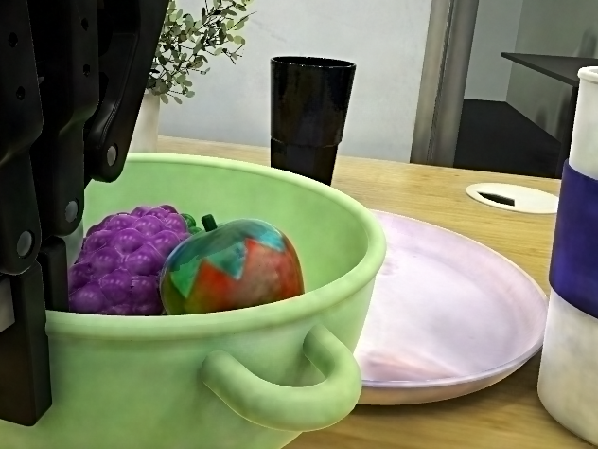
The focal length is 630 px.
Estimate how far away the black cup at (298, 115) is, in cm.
53.8
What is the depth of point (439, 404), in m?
0.30
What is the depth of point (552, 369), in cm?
29.2
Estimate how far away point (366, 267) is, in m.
0.17
